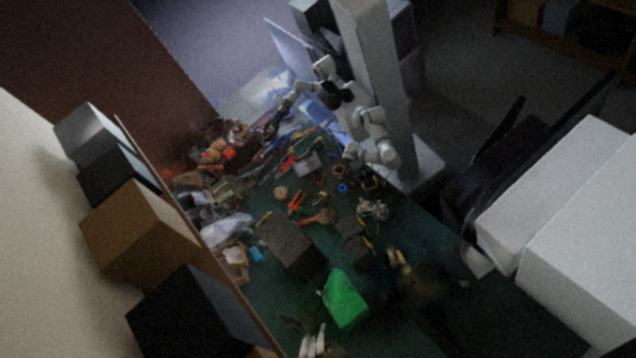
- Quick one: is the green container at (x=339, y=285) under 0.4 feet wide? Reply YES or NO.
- NO
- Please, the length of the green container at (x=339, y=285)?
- 0.8 feet
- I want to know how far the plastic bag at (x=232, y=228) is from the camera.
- 7.5 feet
